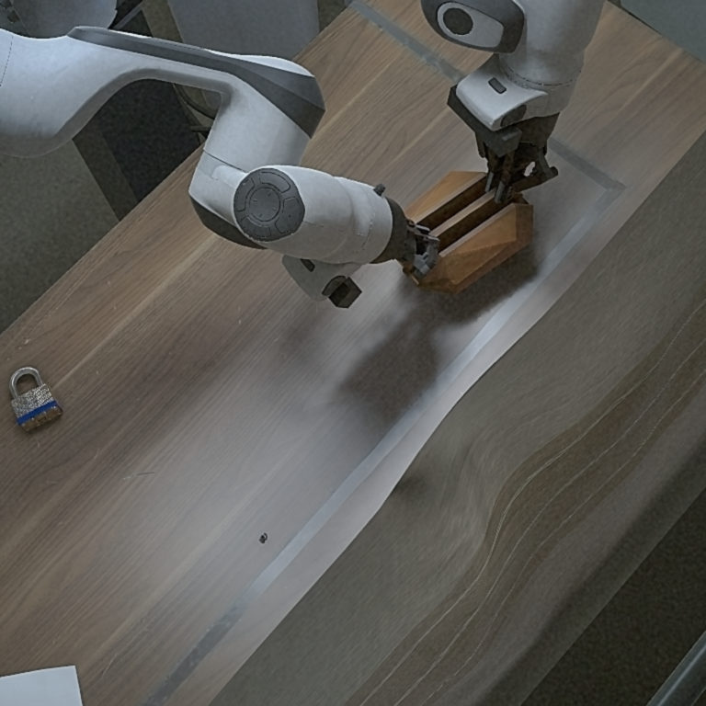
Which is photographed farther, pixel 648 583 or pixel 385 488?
pixel 648 583

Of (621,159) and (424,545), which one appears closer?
(424,545)

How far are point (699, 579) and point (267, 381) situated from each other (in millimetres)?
1070

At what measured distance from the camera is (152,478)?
1.497 meters

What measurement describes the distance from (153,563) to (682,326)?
2.415 feet

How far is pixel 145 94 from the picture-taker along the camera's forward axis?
1.908 metres

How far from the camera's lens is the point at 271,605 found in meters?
1.421

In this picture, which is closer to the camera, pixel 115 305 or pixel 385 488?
pixel 385 488

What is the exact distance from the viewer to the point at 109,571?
145.8 centimetres

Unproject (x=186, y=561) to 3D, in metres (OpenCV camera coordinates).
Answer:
(-0.192, 0.240, 1.452)

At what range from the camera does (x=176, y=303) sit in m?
1.586

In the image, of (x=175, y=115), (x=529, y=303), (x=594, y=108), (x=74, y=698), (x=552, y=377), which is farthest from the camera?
(x=175, y=115)

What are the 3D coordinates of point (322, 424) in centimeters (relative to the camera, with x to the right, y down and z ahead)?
(-3.7, 8.5, 150.0)

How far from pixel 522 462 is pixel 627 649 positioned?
1.441 metres

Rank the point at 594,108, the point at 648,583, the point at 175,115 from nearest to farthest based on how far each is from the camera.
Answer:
the point at 594,108, the point at 175,115, the point at 648,583

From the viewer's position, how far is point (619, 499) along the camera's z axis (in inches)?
49.78

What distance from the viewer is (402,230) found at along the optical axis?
52.94 inches

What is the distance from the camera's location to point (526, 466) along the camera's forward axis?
893 mm

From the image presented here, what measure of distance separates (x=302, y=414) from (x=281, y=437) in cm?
3.8

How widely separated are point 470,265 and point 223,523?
416 mm

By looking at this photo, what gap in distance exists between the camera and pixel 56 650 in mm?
1428

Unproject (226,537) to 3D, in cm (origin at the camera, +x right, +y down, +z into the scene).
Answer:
(-14.6, 21.3, 145.8)

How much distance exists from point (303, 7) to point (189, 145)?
0.543m
